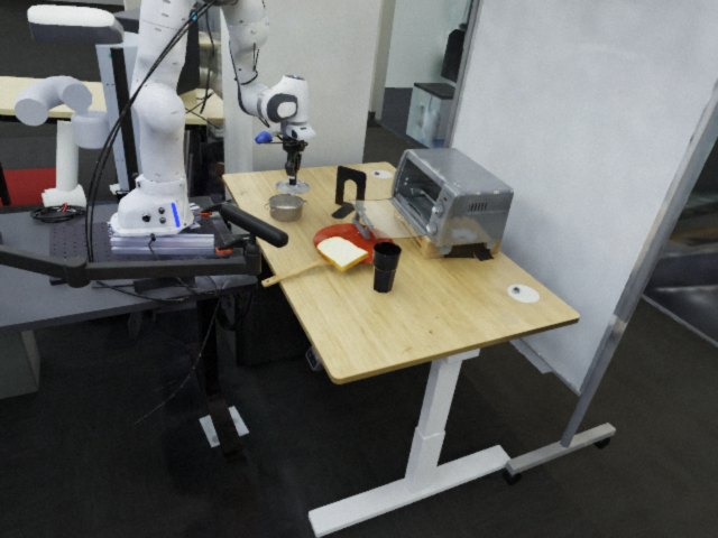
Give the depth of the grey mini oven seen at x=460, y=194 relative to the camera. Give it in m. Reply in plain English.
=> 1.47 m or so.
which one is more distant the steel pot seen at x=285, y=204 or pixel x=91, y=321
Reply in plain English.
=> It would be pixel x=91, y=321.
Camera-to-pixel x=102, y=330 range? Give it in m. Reply in plain English.
=> Roughly 2.24 m from the viewpoint.
Where along the depth axis is the black cup seen at x=383, y=280, counting from the camera? Give it in m. Reply in plain English.
=> Around 1.41 m.
Depth-wise, which is further back, the black bookend seen at x=349, y=173 or the bread slice seen at x=341, y=250? Reply in plain English.
=> The black bookend is the more distant one.
